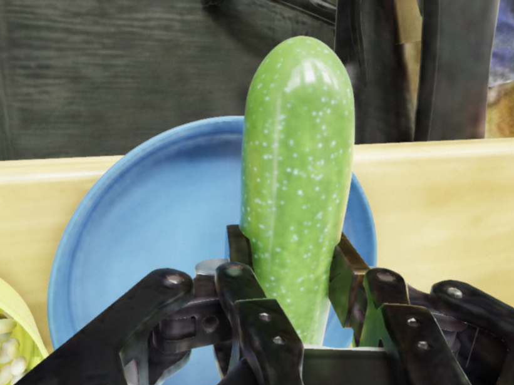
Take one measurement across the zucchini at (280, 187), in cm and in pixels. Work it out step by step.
True span ≈ 3.9 cm
Opposite edges: (240, 184), (348, 193)
Apparent span = √((348 - 240)² + (193 - 184)²) = 108 px
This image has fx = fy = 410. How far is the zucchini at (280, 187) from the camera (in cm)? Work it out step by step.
Depth = focal length · true span / apparent span = 410 · 3.9 / 108 = 14.8 cm
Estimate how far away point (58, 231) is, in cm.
20.6
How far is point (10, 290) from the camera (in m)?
0.192
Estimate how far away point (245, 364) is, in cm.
9.1
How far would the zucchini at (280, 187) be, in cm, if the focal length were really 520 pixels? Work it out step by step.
Depth = focal length · true span / apparent span = 520 · 3.9 / 108 = 18.8 cm
